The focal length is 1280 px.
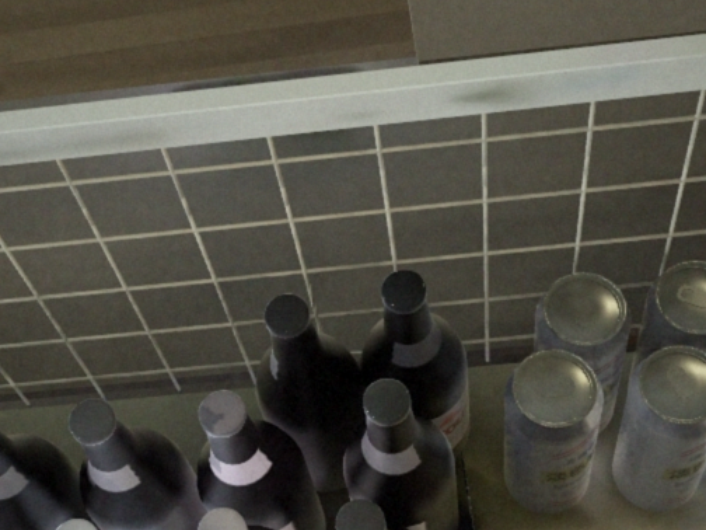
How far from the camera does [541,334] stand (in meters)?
0.848

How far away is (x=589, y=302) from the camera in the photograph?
844 mm

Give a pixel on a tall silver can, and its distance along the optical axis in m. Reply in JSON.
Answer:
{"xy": [554, 457], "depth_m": 0.836}

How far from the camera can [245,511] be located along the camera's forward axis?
0.820m

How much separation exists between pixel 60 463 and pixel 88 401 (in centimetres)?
10.1

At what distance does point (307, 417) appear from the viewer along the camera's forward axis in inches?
33.41

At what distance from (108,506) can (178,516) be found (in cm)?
5.2

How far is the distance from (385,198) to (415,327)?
83 millimetres

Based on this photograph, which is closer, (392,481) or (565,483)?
(392,481)

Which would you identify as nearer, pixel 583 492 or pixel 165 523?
pixel 165 523

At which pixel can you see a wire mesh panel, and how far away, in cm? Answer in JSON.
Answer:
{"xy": [306, 276], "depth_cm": 87.3}

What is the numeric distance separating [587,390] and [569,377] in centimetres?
1.4

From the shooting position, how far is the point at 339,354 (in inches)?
33.77

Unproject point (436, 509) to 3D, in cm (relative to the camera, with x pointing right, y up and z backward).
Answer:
(5.5, -16.0, -83.9)

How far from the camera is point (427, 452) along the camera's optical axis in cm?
80.9

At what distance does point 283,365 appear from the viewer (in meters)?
0.822

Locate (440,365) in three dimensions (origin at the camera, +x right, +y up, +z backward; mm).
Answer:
(58, -66, -845)

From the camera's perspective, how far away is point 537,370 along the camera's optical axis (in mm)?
825
